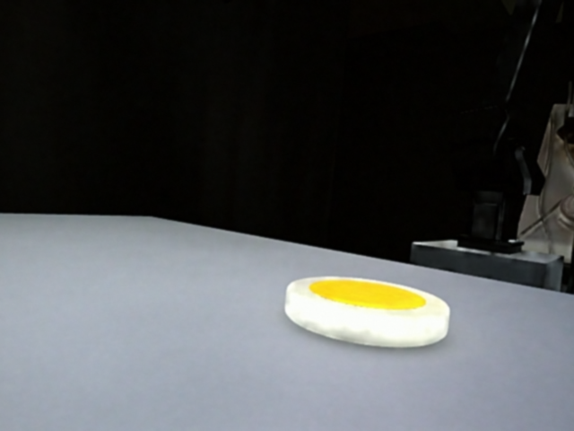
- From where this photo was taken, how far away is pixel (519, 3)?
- 49.8 cm
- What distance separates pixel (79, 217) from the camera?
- 41.4 cm
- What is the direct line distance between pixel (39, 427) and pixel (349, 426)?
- 5.3 cm
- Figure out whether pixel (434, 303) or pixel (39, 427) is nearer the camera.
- pixel (39, 427)
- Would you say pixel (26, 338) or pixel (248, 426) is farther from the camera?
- pixel (26, 338)
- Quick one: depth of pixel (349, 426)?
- 7.6 cm
